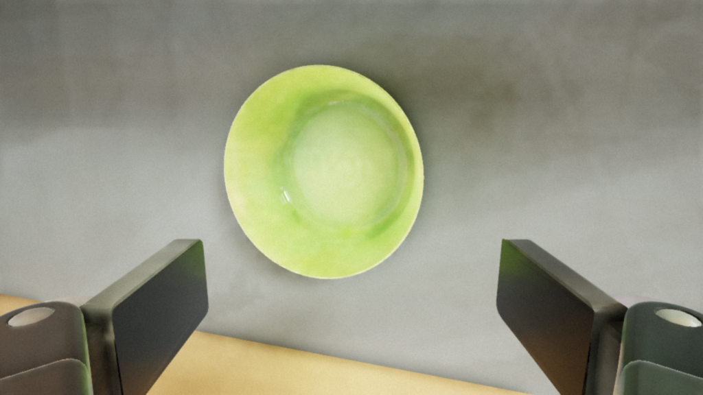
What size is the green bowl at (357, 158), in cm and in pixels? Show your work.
Physical span ≈ 12.4 cm
Edges: (323, 65), (323, 279)
Span in pixels = 279 - 65 = 214 px
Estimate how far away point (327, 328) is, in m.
0.28
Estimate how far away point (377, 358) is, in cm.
27.3
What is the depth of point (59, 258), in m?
0.35
